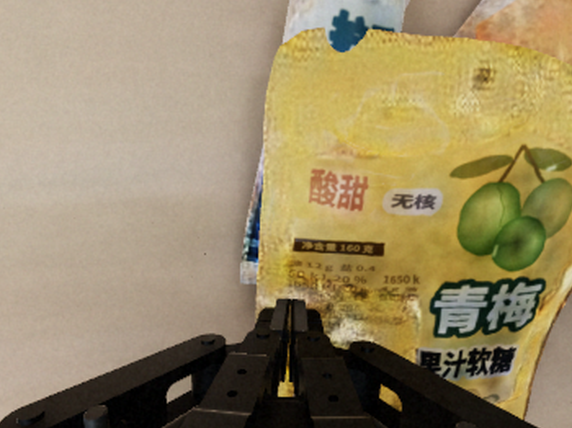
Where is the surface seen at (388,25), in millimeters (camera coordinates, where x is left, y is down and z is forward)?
(-40, -69, 134)

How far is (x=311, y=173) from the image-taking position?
13.9cm

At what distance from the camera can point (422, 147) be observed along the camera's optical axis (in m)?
0.137

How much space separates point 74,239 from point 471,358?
210 millimetres

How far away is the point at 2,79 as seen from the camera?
150 millimetres

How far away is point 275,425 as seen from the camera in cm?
6.9

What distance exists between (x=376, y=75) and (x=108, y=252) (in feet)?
0.471

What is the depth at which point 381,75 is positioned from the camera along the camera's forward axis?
0.437 ft

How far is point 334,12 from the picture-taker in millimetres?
129

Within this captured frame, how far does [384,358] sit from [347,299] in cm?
5.3

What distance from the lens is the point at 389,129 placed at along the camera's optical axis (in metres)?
0.138

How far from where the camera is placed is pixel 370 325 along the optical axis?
15.3cm

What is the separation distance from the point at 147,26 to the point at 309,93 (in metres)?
0.078

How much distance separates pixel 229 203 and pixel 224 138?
0.101 feet

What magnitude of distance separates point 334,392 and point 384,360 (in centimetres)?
3.1

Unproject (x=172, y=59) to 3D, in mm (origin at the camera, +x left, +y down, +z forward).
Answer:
(49, -65, 157)

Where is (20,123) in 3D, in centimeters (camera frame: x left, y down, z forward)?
(11.3, -3.6, 15.2)

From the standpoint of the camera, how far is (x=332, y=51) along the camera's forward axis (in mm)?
132

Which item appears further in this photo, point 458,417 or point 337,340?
point 337,340

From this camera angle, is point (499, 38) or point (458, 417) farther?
point (499, 38)

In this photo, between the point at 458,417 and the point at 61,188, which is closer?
the point at 458,417
